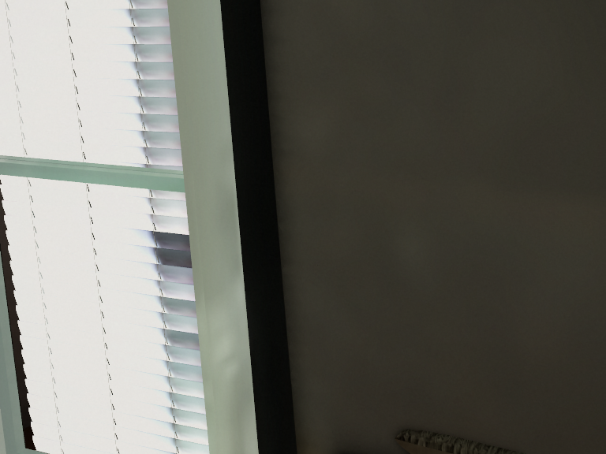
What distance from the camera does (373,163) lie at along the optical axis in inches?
123.66

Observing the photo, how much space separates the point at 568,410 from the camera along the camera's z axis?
2999 millimetres

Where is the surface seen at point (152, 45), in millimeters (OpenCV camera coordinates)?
(-365, -441, 3531)

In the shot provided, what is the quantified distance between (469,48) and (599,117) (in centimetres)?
30.8

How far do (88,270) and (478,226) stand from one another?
1.263 metres

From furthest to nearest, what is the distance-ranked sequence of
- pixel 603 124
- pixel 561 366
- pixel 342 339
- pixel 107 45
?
pixel 107 45, pixel 342 339, pixel 561 366, pixel 603 124

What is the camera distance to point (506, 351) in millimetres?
3054

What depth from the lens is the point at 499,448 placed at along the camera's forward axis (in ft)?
10.243

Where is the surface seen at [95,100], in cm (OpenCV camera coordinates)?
(-52.7, -32.1, 369.1)

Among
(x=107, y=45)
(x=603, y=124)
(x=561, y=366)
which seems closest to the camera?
(x=603, y=124)

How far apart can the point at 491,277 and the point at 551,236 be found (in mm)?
174

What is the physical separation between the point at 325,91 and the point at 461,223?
1.387 ft

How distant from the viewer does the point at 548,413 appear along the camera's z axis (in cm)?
303.0

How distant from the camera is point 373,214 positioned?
10.412 ft

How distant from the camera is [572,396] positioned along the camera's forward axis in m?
2.985

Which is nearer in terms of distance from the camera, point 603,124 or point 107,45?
point 603,124

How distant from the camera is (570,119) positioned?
9.309ft

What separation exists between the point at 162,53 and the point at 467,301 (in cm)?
100.1

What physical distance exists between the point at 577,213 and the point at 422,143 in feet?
1.222

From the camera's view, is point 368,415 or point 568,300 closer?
point 568,300

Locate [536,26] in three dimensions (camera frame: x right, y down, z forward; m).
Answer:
(0.454, -0.391, 2.834)

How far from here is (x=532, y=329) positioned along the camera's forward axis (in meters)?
3.004

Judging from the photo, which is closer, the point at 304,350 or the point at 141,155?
the point at 304,350
